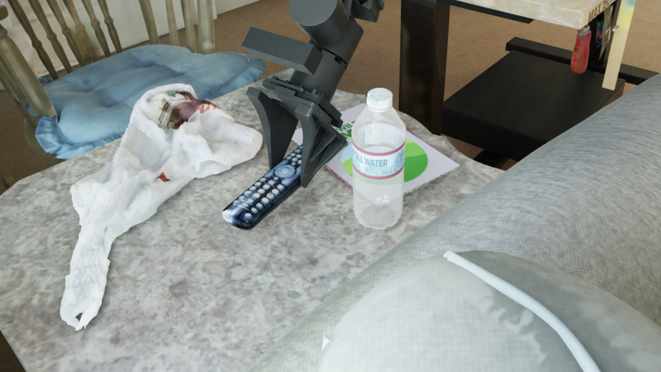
Let me know the depth of the white tea towel @ x=182, y=128. Answer in inches. 36.5 inches.
what is distance between pixel x=574, y=188 and pixel x=592, y=294
Answer in inches. 12.3 inches.
Depth estimate for the black remote control @ x=240, y=212, please. Answer in inches. 29.6 inches.
Pick the nearer of the clear plastic water bottle @ x=376, y=180 and pixel x=232, y=99. The clear plastic water bottle @ x=376, y=180.
Distance of the white tea towel @ x=182, y=128 relative to the black remote control @ x=240, y=212 in inches? 9.4 inches.
Work out how far pixel x=592, y=294 is from the camera's viewpoint. Answer in inches. 13.5 inches.
